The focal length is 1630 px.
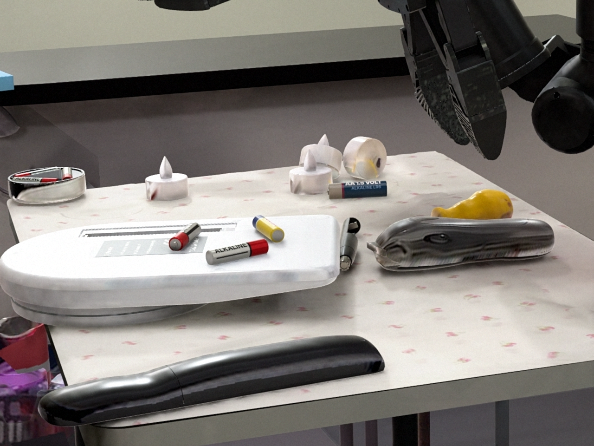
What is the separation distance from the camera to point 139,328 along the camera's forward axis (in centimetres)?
104.1

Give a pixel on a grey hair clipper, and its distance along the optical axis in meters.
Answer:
[448, 240], 1.131 meters

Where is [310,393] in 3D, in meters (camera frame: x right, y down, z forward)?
(0.007, 0.095, 0.913)

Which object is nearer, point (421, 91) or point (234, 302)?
point (234, 302)

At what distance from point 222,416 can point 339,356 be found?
7.9cm

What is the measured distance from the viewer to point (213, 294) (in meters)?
1.03

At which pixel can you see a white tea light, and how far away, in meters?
[159, 190], 1.397 meters

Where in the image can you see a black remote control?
[158,385]

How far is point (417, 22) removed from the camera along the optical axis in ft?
3.84

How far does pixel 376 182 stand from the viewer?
1373 mm

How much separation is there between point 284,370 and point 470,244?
0.870 ft

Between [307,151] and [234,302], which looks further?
[307,151]

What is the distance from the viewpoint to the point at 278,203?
4.488ft

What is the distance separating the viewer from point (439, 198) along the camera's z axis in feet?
4.46

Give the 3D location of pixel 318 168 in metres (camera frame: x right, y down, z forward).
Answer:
(0.019, -0.047, 1.415)

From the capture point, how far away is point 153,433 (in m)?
0.89

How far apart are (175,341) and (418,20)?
316 mm

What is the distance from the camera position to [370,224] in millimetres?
1283

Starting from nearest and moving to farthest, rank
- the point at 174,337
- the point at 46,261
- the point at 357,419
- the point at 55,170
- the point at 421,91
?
1. the point at 357,419
2. the point at 174,337
3. the point at 46,261
4. the point at 421,91
5. the point at 55,170

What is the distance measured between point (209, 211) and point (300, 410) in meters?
0.47
